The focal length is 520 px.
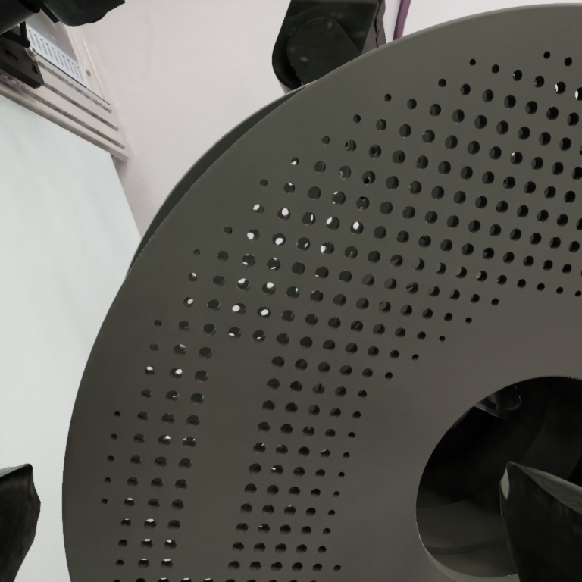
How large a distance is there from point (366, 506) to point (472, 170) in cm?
7.3

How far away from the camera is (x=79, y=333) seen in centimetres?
48.5

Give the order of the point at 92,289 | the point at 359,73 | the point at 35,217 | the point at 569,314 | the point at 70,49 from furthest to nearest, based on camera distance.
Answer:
the point at 70,49 → the point at 92,289 → the point at 35,217 → the point at 569,314 → the point at 359,73

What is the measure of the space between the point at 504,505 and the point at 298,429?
4.0cm

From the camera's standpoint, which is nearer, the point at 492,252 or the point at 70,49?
the point at 492,252

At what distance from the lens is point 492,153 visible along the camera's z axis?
0.542 ft

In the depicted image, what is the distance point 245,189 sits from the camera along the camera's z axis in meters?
0.090

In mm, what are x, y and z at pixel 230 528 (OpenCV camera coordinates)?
(-12, 49, 107)

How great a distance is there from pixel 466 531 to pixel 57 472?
1.087ft

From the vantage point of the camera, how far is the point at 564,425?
15.9 centimetres

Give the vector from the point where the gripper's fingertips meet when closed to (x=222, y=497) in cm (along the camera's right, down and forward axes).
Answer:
(-0.9, -0.7, 0.7)

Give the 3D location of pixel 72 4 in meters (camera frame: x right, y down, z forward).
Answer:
(-0.186, -0.244, 0.445)

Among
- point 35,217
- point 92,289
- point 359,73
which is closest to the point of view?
point 359,73

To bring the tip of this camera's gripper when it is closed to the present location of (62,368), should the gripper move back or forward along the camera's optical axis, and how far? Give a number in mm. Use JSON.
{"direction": "forward", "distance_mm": 345}

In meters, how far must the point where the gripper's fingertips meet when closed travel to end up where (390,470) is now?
0.031

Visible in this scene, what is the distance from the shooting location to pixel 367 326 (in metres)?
0.101

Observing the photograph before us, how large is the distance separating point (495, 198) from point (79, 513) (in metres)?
0.099

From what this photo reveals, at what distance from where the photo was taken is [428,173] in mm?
96

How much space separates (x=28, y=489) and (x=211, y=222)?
58 millimetres

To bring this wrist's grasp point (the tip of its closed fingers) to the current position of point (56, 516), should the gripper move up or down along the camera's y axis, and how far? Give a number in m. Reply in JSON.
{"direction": "down", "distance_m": 0.113}

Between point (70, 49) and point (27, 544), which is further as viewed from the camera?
point (70, 49)

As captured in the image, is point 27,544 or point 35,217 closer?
point 27,544

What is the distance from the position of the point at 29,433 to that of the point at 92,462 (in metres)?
0.329

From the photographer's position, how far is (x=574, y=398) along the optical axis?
0.508 ft

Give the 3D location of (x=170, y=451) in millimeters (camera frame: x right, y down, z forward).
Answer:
(-23, 31, 100)

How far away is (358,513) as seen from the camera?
112 millimetres

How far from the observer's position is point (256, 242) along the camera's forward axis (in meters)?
0.093
